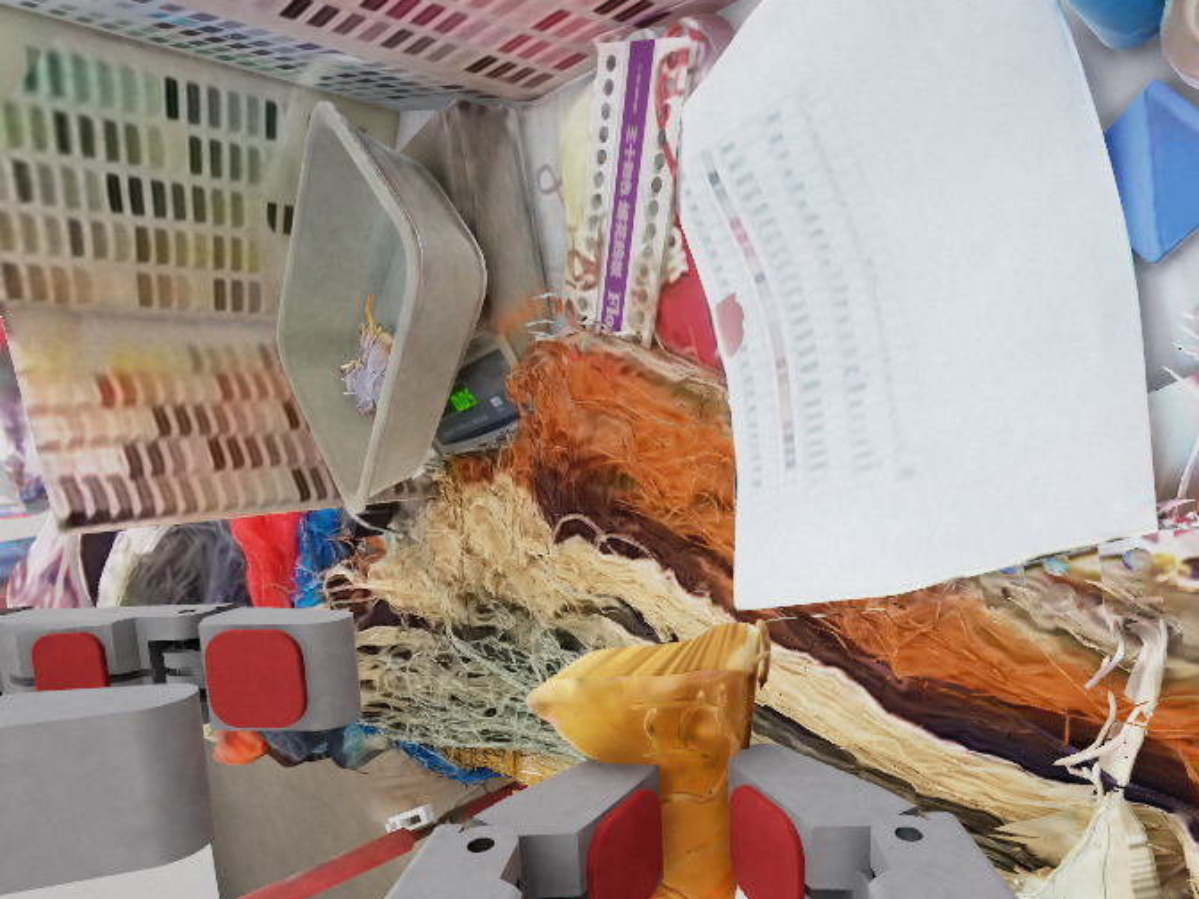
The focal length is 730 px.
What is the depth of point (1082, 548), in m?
0.295
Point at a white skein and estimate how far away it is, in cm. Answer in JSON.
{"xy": [1108, 885], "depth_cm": 29.1}
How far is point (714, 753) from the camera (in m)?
0.202
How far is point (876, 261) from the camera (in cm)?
38.2
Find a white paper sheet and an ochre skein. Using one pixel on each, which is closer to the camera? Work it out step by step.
White paper sheet: pixel (816, 147), depth ≈ 37.0 cm
Ochre skein: pixel (641, 716), depth ≈ 18.9 cm
Compare the depths: 18.9 < 37.0
Closer to the camera: ochre skein
